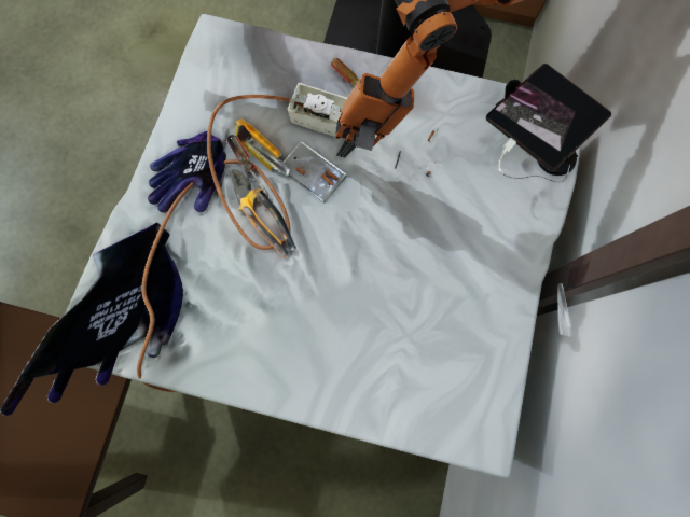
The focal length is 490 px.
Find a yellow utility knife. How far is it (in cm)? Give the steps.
Location: (261, 152)
Opposite edges: (236, 126), (288, 173)
Span in pixels = √((288 - 236)² + (173 - 126)²) = 70 px
Physical span ≈ 13.7 cm
Depth = focal length × physical span / span in pixels = 490 × 13.7 / 70 = 95.9 cm
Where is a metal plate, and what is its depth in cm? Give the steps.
Location: (320, 186)
Opposite edges: (289, 155), (336, 189)
Span in pixels = √((336 - 289)² + (189 - 155)²) = 58 px
Physical span ≈ 11.2 cm
Depth = focal length × physical span / span in pixels = 490 × 11.2 / 58 = 94.6 cm
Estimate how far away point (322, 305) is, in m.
0.865
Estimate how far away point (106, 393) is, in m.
1.169
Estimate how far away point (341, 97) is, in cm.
90.5
